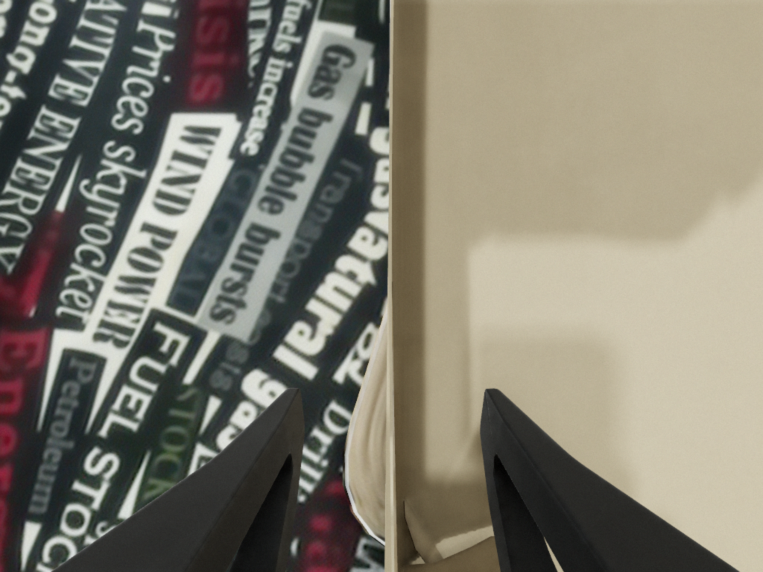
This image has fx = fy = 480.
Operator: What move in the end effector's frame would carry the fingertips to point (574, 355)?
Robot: right by 6.4 centimeters; down by 2.2 centimeters; forward by 4.9 centimeters
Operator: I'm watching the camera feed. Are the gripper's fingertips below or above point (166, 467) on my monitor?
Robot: above
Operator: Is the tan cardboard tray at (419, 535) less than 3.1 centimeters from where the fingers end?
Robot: no
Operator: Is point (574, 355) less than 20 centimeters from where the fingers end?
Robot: yes
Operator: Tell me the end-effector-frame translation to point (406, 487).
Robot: right by 0.6 centimeters; down by 6.0 centimeters; forward by 2.4 centimeters
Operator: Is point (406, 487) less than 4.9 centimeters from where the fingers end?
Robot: no
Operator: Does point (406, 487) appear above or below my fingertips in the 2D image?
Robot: below
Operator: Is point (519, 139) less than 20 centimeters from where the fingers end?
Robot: yes
